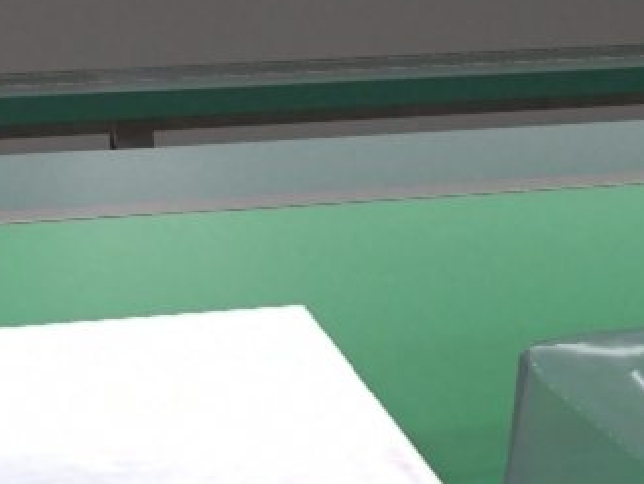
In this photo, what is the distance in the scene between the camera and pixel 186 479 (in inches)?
8.37

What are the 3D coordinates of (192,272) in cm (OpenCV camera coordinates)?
(-3.6, 0.9, 47.8)

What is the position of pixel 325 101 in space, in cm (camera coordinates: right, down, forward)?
(0.5, -15.5, 189.0)

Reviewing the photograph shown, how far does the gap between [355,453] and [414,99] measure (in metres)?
1.696

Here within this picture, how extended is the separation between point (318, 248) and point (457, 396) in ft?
0.697

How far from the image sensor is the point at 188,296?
1.433 feet

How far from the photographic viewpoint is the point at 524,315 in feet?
1.252

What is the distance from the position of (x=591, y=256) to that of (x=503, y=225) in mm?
82

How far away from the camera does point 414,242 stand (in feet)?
1.691

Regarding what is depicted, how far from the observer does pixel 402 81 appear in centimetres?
189.9

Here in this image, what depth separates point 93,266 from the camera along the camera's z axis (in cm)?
50.1

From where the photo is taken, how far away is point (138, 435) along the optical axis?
0.237m

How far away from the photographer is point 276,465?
21.6 centimetres

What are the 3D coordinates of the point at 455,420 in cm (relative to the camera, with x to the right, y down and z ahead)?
(2.3, 3.0, 28.7)

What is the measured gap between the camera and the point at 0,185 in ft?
2.564
